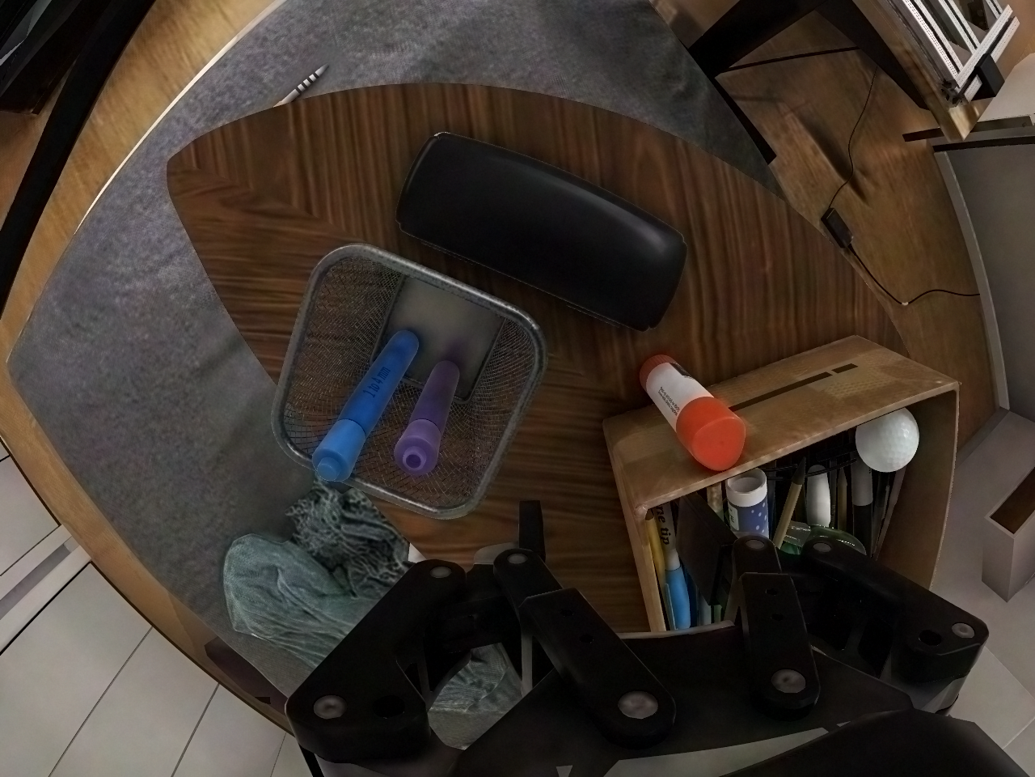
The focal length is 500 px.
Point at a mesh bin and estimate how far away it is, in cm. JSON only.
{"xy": [464, 318], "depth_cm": 29.0}
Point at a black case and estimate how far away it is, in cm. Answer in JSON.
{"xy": [545, 214], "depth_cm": 24.1}
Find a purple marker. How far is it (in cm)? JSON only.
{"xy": [435, 401], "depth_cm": 23.4}
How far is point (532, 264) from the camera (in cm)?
24.9
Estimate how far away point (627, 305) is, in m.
0.255
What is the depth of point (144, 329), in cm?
71.7
